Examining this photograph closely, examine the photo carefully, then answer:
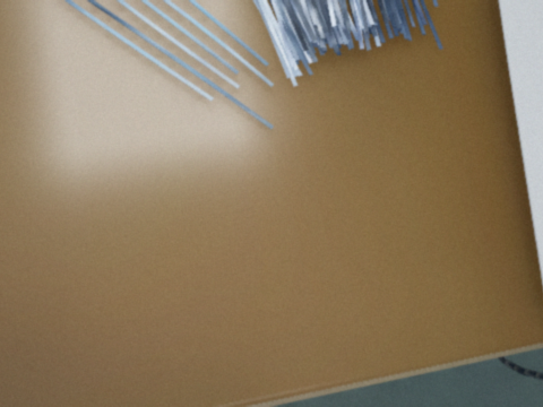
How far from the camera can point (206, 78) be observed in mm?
263

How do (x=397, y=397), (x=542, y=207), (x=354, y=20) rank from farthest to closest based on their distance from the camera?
1. (x=397, y=397)
2. (x=354, y=20)
3. (x=542, y=207)

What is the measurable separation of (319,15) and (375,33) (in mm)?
22

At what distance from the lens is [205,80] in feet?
0.861

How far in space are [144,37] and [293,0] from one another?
5.6cm

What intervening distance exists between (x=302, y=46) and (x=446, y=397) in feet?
2.697

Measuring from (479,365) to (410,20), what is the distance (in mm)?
824

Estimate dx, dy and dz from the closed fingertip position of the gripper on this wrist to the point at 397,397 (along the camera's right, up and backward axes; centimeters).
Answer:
(17.5, -24.2, -89.5)

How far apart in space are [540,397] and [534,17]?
0.846 meters

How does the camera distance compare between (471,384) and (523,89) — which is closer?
(523,89)

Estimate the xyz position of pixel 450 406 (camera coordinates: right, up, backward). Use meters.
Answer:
(0.239, -0.270, -0.993)

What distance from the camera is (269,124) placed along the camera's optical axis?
260mm

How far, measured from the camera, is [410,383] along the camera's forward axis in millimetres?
996

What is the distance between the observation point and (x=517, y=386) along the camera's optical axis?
101.5cm

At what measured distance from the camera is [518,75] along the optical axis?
273 millimetres

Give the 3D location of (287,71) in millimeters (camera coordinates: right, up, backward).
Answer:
(6, 48, -270)

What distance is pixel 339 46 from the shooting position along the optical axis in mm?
274

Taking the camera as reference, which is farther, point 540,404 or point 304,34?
point 540,404

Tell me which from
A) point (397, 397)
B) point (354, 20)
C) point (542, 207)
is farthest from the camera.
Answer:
point (397, 397)

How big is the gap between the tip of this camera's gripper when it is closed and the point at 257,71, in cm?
18.4

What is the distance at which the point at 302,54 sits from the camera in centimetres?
27.2

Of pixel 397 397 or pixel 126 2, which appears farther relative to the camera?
pixel 397 397

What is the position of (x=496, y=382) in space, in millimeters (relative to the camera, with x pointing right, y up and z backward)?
(304, -243, -1013)

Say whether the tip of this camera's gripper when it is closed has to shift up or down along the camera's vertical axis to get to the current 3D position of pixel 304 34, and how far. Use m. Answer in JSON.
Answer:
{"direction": "up", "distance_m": 0.077}

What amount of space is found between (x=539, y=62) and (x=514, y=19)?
2.0 cm

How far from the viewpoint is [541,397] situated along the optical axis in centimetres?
101.4

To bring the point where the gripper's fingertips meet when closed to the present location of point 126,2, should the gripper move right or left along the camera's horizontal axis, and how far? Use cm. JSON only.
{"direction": "left", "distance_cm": 4.5}
